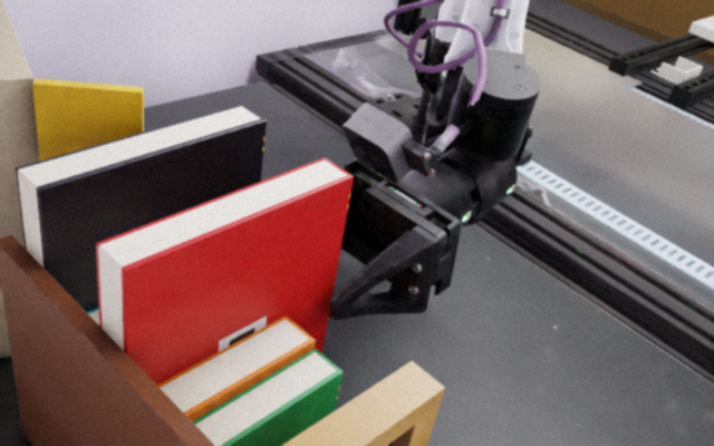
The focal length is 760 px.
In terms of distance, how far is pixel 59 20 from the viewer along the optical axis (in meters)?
0.881

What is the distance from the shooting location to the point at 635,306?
30.40 inches

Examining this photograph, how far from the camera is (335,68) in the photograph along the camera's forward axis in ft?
3.646

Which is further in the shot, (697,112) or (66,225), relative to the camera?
(697,112)

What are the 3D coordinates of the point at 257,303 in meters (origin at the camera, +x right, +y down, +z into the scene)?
(-0.059, 0.047, 0.448)

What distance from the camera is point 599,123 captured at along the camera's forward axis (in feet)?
3.600

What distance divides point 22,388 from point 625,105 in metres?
0.960

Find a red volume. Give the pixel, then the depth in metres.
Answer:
[258,241], 0.418 metres

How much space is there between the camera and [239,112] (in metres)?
0.498

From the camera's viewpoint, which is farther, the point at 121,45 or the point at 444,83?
the point at 121,45

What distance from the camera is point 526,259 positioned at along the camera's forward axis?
799mm

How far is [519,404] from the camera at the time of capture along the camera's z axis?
2.061 ft

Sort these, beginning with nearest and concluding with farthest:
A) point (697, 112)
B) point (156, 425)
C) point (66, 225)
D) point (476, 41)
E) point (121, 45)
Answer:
point (156, 425) → point (66, 225) → point (476, 41) → point (121, 45) → point (697, 112)

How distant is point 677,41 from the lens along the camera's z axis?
1.399 metres

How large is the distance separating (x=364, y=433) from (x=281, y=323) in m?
0.124

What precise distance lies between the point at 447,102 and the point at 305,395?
0.296 metres

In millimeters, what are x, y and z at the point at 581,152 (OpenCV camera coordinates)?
(299, -94, 1015)

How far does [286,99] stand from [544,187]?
1.168ft
